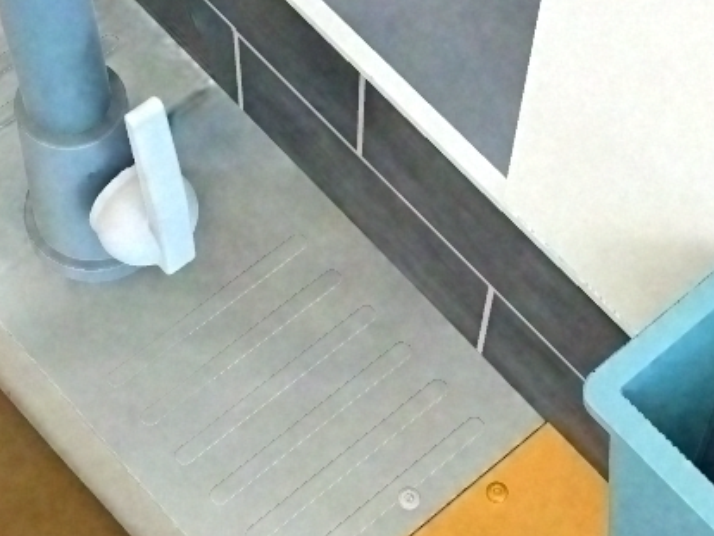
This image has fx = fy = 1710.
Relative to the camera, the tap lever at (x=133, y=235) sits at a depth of 53.2 cm.
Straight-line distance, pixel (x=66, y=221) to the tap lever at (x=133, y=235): 4.2 cm.
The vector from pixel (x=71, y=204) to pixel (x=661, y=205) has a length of 21.4 cm.
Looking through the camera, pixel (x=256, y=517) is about 55.0 cm away.
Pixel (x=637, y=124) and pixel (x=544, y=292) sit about 10.9 cm from each other.
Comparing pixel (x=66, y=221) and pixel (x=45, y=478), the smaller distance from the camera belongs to pixel (x=66, y=221).
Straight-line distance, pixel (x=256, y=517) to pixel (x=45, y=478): 13.9 cm.
